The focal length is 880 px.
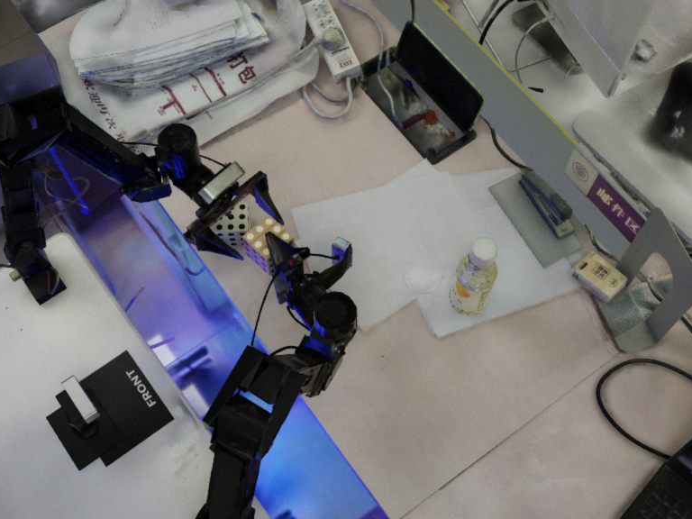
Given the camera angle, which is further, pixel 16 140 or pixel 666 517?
pixel 666 517

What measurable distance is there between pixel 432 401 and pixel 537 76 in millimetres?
694

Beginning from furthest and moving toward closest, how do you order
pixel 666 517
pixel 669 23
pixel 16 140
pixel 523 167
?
pixel 669 23
pixel 523 167
pixel 666 517
pixel 16 140

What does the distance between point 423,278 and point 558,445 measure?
1.163 feet

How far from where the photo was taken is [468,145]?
1655 millimetres

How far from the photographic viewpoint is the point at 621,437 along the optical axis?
1418 millimetres

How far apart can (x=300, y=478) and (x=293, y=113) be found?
0.922m

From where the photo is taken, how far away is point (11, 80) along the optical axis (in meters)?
2.299

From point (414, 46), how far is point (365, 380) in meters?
0.663

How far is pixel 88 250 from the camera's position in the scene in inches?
93.98

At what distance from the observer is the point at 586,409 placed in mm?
1438

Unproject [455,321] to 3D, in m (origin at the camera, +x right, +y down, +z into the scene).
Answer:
(0.186, 0.105, 1.499)

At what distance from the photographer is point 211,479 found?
1.124 m

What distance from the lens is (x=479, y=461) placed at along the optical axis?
140.0 centimetres

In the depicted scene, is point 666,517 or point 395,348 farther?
point 395,348

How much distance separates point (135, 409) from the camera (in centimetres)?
143.4

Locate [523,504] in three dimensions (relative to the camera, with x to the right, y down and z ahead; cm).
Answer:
(27.5, 38.0, 137.2)

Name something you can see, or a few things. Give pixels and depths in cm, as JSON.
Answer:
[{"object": "puzzle cube", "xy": [250, 238], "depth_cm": 135.1}, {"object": "flat grey plate", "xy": [517, 206], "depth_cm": 159.4}, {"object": "clear plastic bottle", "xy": [465, 295], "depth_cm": 143.1}, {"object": "black hinged lid", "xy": [432, 76], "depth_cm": 168.5}]
